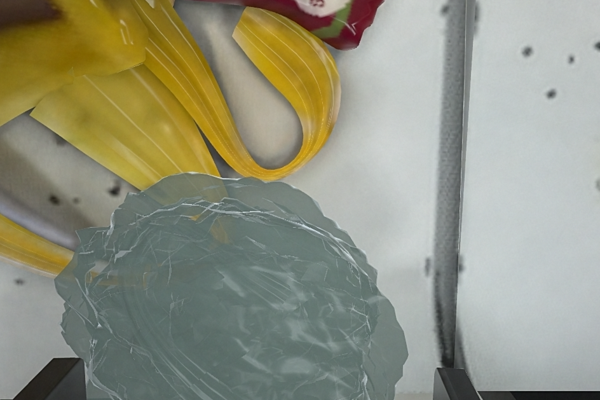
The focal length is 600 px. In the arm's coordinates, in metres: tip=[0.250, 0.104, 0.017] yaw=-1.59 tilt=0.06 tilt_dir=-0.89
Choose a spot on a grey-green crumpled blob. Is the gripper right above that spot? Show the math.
Grey-green crumpled blob: pixel (314, 353)
Spot straight below the gripper: (269, 323)
Gap right in the image: about 0.015 m
Gap up in the image: about -0.012 m
Image right, in the arm's axes = (cos(yaw), sin(yaw)) = (cos(-1.59), sin(-1.59)) = (-0.019, -1.000)
Image up, in the arm's axes = (-sin(yaw), cos(yaw)) = (1.000, -0.019)
Move = gap right * image right + gap up * image up = 0.015 * (-0.019, -1.000) + (-0.012) * (1.000, -0.019) = (-0.012, -0.015) m
Target = tip + move = (0.250, 0.104) + (-0.012, -0.015) = (0.238, 0.089) m
Length of the move = sqrt((-0.012)^2 + (-0.015)^2) = 0.019 m
Lined up (within 0.02 m)? 0.019 < 0.02, so yes
